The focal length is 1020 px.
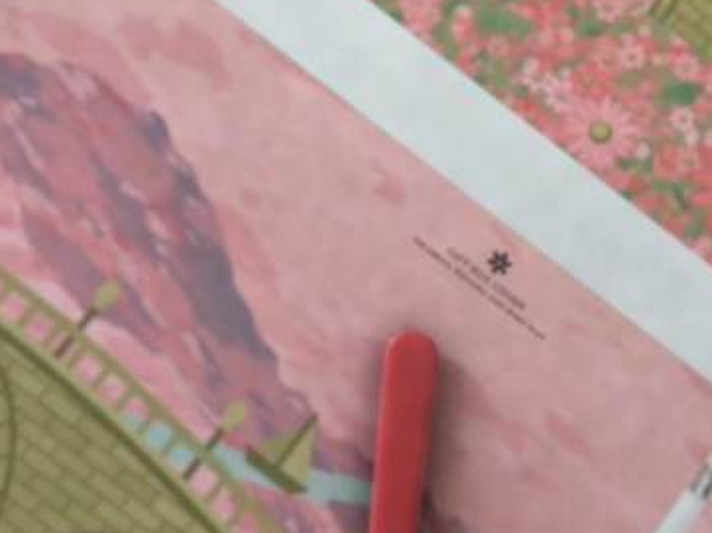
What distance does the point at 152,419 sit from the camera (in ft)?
0.865

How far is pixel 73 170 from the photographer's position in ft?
0.878

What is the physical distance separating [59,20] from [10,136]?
0.109 feet

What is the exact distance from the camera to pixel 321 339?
269 millimetres

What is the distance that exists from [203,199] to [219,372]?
0.149ft

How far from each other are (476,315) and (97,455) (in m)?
0.104

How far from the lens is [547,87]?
0.279 metres

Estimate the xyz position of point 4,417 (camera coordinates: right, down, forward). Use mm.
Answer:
(-88, 38, 261)

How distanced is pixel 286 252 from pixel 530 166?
0.070 m

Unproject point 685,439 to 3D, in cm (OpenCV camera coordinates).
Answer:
(8.9, 4.7, 27.3)

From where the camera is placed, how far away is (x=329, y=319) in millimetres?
269

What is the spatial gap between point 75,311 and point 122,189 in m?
0.034

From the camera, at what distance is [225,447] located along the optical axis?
0.868 ft

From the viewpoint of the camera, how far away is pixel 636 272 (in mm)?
276

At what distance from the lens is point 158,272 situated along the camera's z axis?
26.7 cm

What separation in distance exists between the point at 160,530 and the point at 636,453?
0.415ft

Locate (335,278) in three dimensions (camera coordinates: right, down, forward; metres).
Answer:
(-0.005, 0.003, 0.270)

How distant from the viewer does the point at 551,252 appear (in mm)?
275
